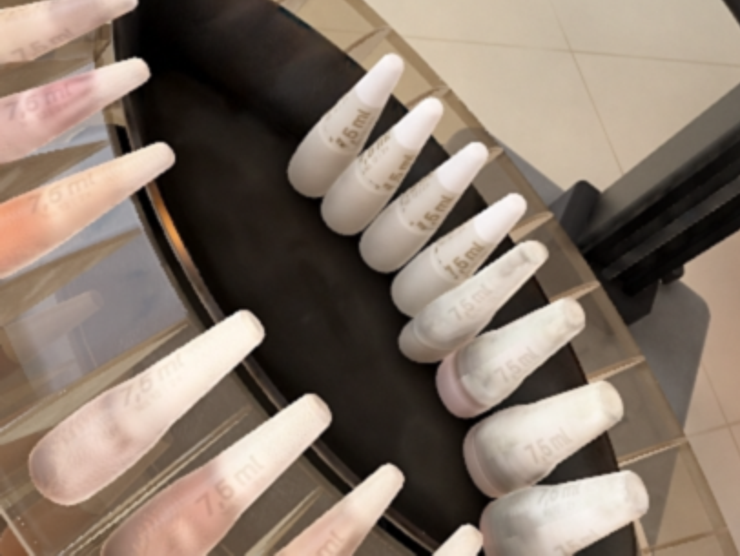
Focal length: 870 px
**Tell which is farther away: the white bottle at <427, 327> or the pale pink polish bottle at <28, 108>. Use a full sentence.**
Looking at the white bottle at <427, 327> and the pale pink polish bottle at <28, 108>, the one further back is the white bottle.

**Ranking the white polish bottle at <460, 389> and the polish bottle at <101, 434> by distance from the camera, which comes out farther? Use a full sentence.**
Measured from the camera, the farther of the white polish bottle at <460, 389> and the polish bottle at <101, 434> is the white polish bottle.

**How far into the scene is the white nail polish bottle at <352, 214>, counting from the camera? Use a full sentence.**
The photo places the white nail polish bottle at <352, 214> at a depth of 36.6cm.

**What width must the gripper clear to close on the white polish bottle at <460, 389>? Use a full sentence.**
The real-world width of the white polish bottle at <460, 389> is close to 2.2cm.

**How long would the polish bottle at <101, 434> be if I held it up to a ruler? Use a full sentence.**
Taking its longest dimension, the polish bottle at <101, 434> measures about 8.7cm.

